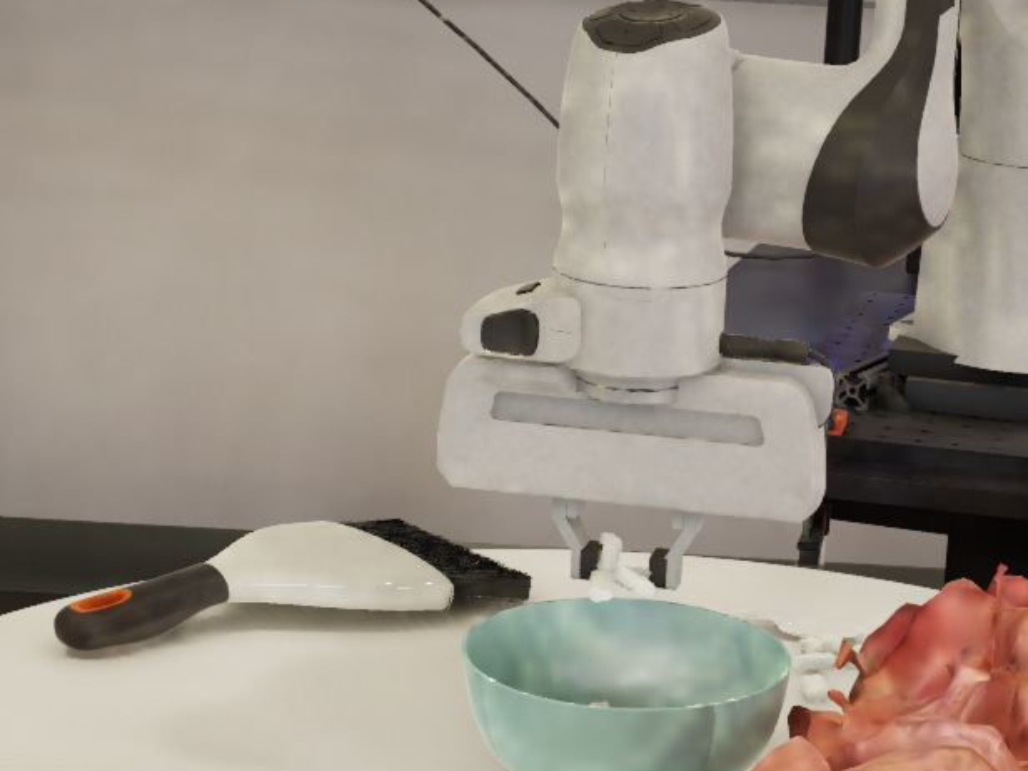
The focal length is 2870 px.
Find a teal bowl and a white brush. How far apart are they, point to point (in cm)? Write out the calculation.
Teal bowl: at (578, 656), depth ≈ 156.4 cm
White brush: at (376, 569), depth ≈ 170.7 cm
Offset across the image ≈ 13.2 cm
Depth offset = 170.7 - 156.4 = 14.3 cm
Straight-line distance = √(offset across the image² + depth offset²) = √(13.2² + 14.3²) = 19.5 cm
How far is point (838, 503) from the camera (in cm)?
200.3
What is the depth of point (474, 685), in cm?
145.3
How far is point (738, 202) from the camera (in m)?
1.473
